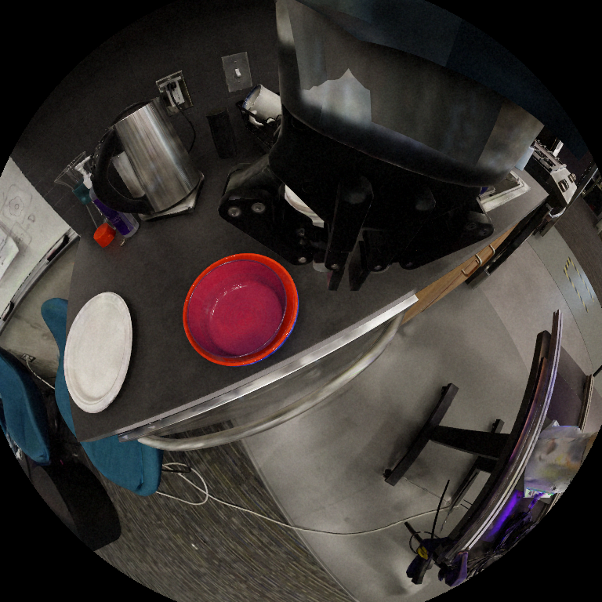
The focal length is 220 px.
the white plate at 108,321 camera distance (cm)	30.5
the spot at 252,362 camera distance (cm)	21.9
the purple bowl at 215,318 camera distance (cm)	28.3
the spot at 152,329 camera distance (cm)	29.5
